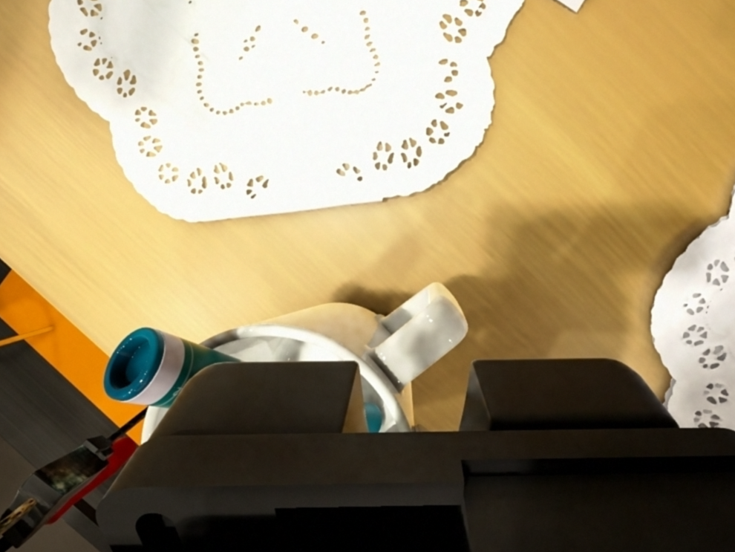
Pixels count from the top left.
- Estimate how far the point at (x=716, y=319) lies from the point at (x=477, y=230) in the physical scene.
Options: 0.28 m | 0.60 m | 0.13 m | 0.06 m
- 0.13 m
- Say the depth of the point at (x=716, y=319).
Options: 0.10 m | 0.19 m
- 0.19 m
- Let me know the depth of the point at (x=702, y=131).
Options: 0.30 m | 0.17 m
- 0.17 m
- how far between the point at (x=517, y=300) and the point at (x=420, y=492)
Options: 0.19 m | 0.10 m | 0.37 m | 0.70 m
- 0.19 m
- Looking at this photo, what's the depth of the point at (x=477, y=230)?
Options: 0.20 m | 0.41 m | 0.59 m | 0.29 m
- 0.20 m
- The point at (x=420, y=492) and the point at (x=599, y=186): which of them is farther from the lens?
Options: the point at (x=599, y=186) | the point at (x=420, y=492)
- the point at (x=599, y=186)
